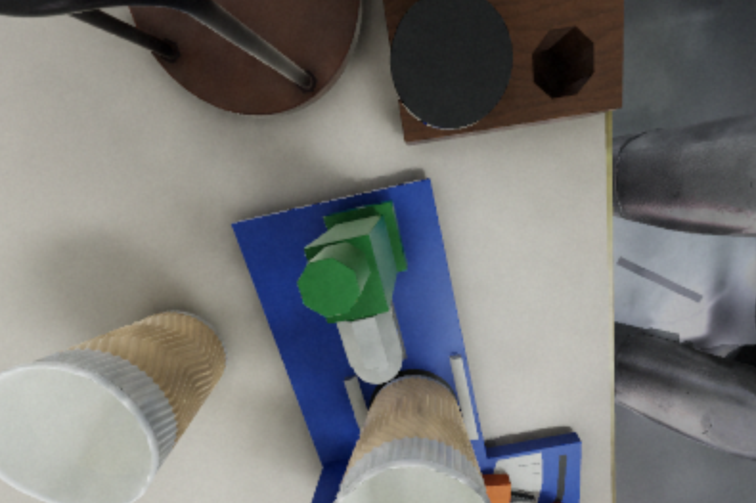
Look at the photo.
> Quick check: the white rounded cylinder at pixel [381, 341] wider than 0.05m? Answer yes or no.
No
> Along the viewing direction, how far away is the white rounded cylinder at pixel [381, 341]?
Approximately 0.152m
